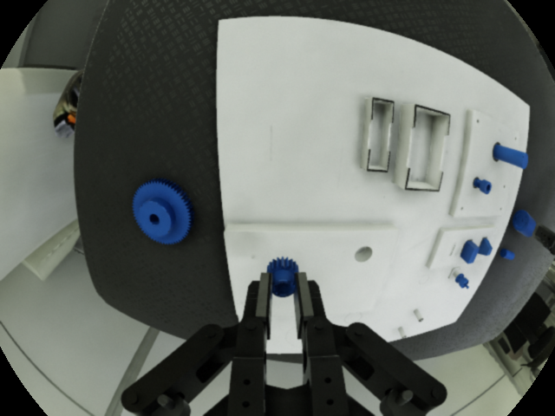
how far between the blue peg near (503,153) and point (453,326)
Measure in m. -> Somewhere around 0.36 meters.
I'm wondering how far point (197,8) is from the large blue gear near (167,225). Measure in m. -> Estimated: 0.19 meters.
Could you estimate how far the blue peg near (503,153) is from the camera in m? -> It's 0.12 meters away.
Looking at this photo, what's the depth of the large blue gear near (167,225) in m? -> Maybe 0.16 meters.
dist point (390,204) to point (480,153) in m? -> Somewhere around 0.12 meters.
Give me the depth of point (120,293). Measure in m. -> That's 0.23 meters.
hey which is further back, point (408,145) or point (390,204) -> Point (390,204) sits farther back.
